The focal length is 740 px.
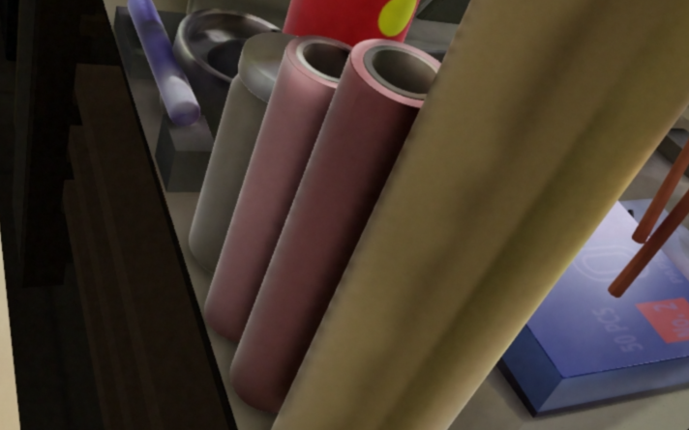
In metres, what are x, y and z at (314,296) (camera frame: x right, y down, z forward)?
(-0.013, 0.034, 0.314)

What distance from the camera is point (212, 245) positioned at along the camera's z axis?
0.42 metres

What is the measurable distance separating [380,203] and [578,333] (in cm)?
14.7

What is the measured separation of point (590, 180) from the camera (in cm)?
20.2

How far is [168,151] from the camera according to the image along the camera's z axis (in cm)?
46.6

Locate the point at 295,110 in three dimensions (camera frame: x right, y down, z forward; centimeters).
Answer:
(-2.0, -4.3, 30.6)

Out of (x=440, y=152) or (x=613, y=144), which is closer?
(x=613, y=144)

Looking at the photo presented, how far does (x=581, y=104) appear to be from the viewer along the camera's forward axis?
18.6 centimetres

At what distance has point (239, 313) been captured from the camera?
0.39 metres

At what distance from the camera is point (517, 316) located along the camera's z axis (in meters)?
0.24

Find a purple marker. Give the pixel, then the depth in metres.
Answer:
[149, 38], 0.524 metres

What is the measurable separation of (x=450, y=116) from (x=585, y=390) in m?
0.19

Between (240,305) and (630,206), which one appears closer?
(240,305)

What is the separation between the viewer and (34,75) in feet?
3.81

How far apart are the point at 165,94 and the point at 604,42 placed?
0.35 metres

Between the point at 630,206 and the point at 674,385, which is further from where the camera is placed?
the point at 630,206

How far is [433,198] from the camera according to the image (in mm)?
222

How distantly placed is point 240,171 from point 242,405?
11.9 cm
